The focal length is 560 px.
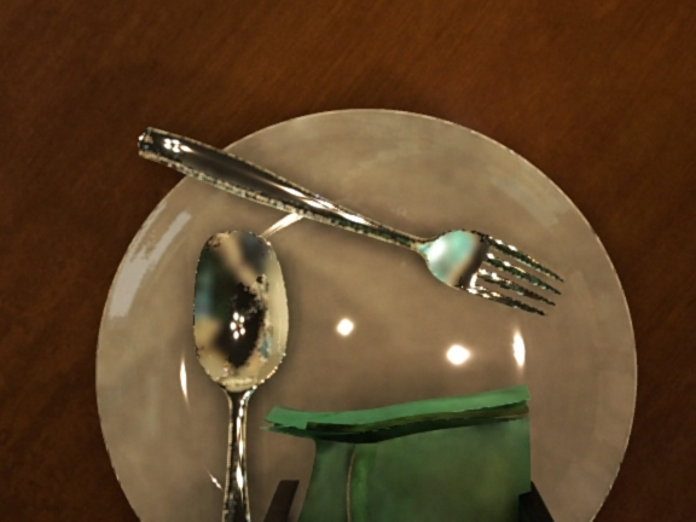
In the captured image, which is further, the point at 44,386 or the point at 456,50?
the point at 44,386

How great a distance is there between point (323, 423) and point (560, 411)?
0.427ft

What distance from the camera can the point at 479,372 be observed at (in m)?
0.247

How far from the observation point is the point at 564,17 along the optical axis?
241mm

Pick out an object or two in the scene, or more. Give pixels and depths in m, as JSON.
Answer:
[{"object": "silver spoon", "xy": [253, 311], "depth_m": 0.251}, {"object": "silver fork", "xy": [199, 163], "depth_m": 0.222}]

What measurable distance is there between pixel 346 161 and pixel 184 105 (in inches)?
3.08

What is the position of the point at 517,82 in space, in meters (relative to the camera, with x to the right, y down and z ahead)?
(0.076, -0.079, 0.244)

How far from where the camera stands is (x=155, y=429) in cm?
24.8

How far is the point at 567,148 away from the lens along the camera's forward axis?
0.244 metres

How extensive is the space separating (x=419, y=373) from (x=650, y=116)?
15.5 centimetres

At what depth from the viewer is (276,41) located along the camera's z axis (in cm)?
25.0

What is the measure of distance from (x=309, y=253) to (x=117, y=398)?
99mm

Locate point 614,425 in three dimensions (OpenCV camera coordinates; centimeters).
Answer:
(11.1, 6.9, 22.5)

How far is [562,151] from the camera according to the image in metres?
0.245

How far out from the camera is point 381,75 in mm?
248

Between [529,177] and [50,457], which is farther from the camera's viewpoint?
[50,457]

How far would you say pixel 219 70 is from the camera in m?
0.253

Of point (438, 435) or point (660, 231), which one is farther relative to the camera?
point (660, 231)
